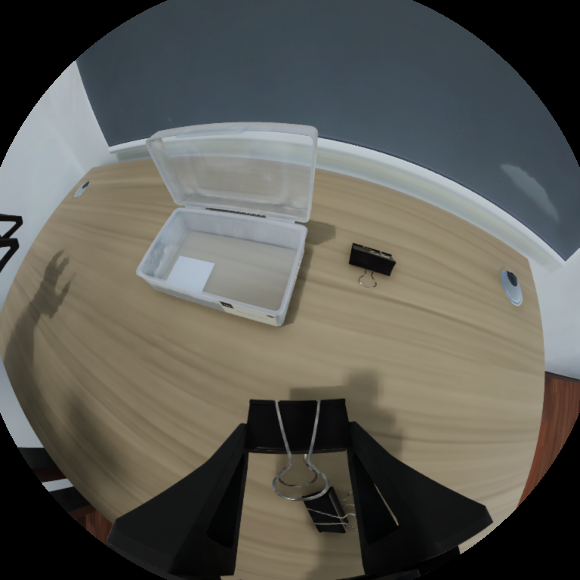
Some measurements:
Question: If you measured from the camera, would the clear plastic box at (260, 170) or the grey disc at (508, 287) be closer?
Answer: the clear plastic box

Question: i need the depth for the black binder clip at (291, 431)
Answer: roughly 8.6 centimetres

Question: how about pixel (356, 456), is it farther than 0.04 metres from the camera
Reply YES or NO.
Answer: YES

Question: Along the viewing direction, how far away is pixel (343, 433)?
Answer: roughly 8.4 centimetres

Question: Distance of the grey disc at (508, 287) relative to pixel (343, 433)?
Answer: roughly 36.0 centimetres

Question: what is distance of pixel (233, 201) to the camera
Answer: roughly 21.9 centimetres

